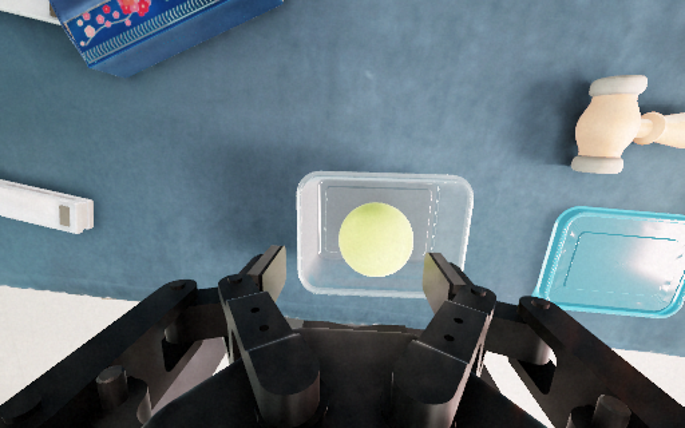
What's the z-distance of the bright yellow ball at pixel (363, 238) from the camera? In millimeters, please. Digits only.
217
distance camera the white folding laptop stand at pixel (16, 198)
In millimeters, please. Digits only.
265
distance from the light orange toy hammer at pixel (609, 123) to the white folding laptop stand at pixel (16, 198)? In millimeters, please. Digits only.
522
